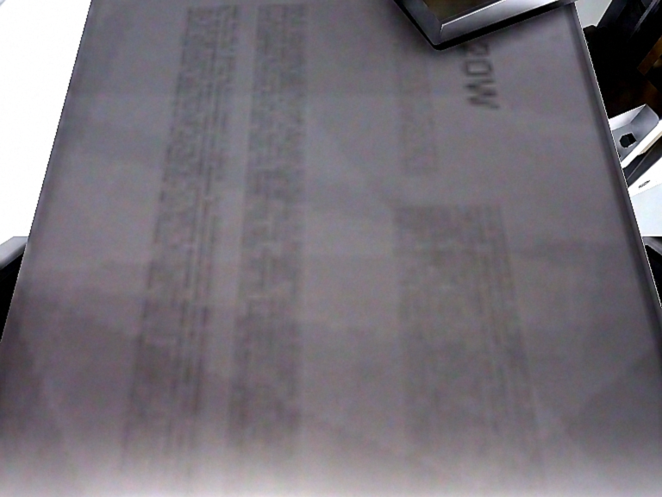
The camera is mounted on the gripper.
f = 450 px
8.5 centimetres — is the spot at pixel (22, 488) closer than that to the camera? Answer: Yes.
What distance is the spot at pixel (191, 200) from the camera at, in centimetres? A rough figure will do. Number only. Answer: 6
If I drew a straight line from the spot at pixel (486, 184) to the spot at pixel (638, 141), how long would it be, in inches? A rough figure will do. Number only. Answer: 4
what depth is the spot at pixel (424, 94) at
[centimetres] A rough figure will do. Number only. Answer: 7
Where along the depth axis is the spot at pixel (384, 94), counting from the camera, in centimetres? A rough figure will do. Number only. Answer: 7
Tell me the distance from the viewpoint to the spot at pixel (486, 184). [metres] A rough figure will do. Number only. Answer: 0.06
